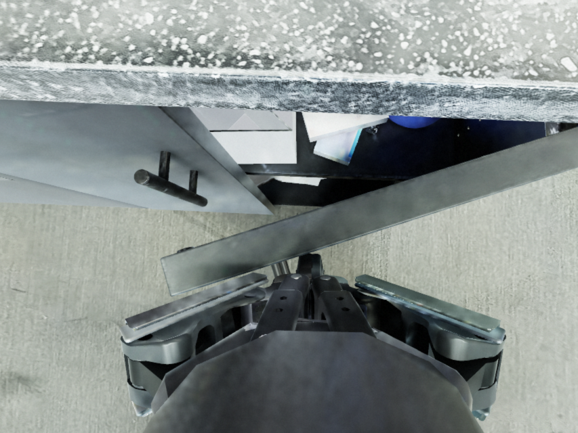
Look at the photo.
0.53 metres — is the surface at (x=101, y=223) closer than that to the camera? Nope
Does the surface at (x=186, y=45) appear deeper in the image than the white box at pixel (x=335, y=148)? Nope
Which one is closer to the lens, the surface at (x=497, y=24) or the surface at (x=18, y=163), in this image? The surface at (x=497, y=24)
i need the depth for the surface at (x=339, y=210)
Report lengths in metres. 0.168 metres
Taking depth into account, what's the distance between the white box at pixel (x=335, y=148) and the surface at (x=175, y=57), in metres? 0.375 metres
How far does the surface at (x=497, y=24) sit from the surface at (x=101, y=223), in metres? 1.084 metres
